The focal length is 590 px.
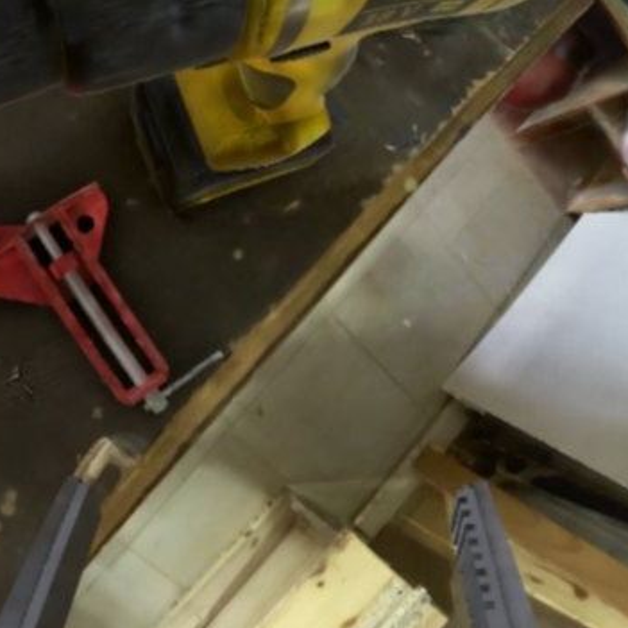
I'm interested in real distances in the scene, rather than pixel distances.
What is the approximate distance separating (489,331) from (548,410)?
1.152ft

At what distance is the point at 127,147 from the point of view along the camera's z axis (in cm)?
27.9

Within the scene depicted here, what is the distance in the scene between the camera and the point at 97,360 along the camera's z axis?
0.811 ft

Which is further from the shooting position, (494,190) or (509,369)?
(494,190)

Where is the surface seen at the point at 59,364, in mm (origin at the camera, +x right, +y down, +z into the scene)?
(-123, 23, 265)

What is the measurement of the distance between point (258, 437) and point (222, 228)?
975mm

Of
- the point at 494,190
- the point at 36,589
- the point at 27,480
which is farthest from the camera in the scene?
the point at 494,190

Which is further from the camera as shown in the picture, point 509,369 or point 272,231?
point 509,369

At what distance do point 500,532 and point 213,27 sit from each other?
0.116 m

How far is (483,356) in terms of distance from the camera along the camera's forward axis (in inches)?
53.96

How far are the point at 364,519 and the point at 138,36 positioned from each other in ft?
4.293

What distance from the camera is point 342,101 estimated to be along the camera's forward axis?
32.4cm

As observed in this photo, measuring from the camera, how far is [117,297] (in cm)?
25.1

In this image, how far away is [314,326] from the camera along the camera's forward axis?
50.14 inches

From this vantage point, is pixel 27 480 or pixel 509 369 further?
pixel 509 369

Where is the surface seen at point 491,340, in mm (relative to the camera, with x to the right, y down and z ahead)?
(433, 64, 1391)

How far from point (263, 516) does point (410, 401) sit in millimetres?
434

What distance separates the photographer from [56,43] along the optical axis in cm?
9.1

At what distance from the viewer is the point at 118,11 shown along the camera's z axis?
0.089 metres

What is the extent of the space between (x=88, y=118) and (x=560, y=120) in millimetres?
1307

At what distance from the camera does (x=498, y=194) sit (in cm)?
147.6

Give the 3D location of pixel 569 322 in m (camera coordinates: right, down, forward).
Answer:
(0.586, 0.016, 1.260)

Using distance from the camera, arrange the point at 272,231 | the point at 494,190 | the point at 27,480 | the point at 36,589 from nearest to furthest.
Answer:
the point at 36,589 < the point at 27,480 < the point at 272,231 < the point at 494,190
